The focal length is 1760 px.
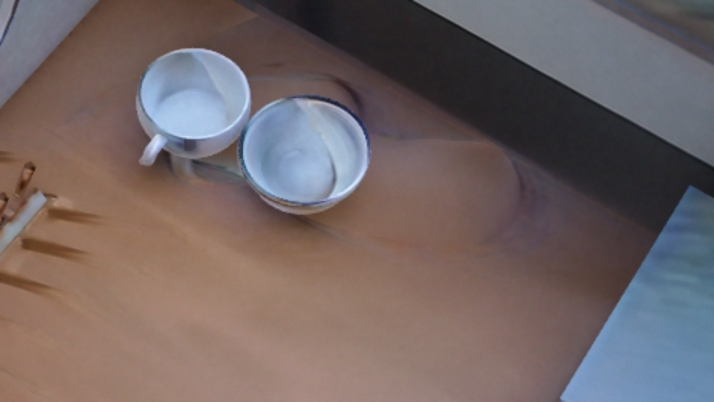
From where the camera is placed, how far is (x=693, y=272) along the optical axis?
1.397m

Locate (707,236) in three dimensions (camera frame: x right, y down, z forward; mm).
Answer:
(282, 29, 1415)

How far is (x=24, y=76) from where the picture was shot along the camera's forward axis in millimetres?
1686

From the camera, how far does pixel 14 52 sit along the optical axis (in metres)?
1.638

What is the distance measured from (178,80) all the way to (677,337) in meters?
0.574

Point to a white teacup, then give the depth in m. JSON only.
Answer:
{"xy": [203, 92], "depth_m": 1.696}

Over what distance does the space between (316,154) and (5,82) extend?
0.299 meters

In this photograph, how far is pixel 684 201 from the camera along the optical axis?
1431 millimetres

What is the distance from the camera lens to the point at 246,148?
1619mm

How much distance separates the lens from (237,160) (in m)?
1.604

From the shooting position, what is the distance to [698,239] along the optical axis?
141.3 centimetres

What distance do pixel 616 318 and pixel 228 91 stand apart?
1.621ft

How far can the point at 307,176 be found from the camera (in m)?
1.646

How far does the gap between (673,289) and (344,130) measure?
0.391 metres

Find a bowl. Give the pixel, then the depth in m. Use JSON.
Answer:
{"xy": [314, 166], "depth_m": 1.651}

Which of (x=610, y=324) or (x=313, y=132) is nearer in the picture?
(x=610, y=324)

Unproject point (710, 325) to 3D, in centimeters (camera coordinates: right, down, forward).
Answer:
(27.6, 9.7, 137.3)
